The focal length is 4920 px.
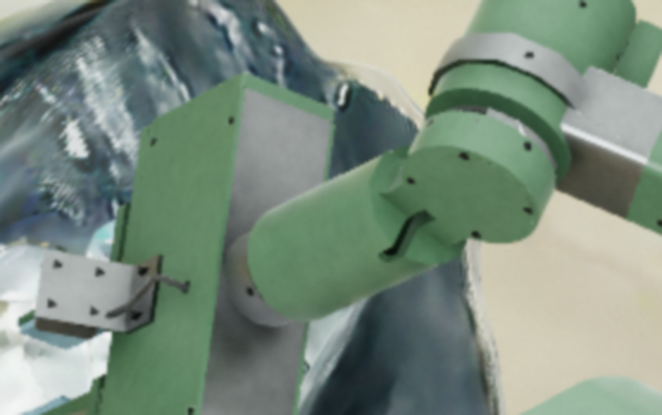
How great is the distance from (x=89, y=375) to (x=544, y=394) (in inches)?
16.93

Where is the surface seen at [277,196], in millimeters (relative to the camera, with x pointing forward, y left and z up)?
(1814, 20, 4)

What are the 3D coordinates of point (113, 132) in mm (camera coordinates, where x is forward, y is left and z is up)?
(2076, 92, 32)

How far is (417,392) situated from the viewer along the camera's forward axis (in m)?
1.875

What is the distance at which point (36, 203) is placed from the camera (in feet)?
6.895

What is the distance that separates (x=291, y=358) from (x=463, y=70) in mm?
155

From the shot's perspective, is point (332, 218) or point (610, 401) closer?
point (610, 401)

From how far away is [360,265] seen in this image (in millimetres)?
1728

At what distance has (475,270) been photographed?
192.4 centimetres

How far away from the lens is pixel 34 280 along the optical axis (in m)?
2.081

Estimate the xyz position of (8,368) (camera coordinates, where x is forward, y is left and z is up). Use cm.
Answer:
(208.4, 13.7, -6.8)

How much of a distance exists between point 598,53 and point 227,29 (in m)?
0.322

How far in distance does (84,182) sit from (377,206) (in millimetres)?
411

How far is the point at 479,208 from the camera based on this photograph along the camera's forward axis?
169.6 cm

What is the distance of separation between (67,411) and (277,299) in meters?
0.139

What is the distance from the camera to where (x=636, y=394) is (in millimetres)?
991

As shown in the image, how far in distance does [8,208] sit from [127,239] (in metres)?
0.252

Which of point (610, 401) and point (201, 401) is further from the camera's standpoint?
point (201, 401)

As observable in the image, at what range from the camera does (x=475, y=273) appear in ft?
6.309

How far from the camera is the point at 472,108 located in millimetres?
1689
